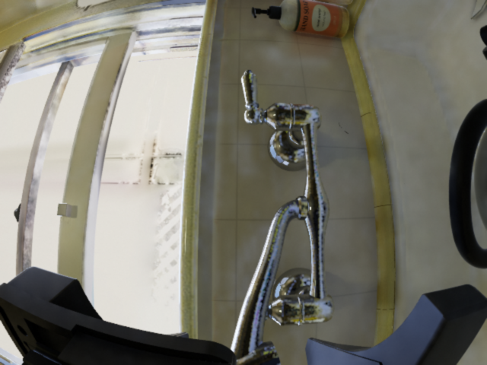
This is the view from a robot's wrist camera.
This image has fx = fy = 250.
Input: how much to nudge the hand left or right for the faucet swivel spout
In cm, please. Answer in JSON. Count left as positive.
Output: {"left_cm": -0.1}
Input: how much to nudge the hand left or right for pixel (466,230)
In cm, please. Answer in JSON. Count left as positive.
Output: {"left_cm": -15.1}
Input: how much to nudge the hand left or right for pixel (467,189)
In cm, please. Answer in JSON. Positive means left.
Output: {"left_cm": -14.6}
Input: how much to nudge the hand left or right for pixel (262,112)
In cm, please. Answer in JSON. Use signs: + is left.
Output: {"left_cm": -0.9}
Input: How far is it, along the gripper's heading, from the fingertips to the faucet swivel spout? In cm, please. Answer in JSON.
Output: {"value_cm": 1.5}
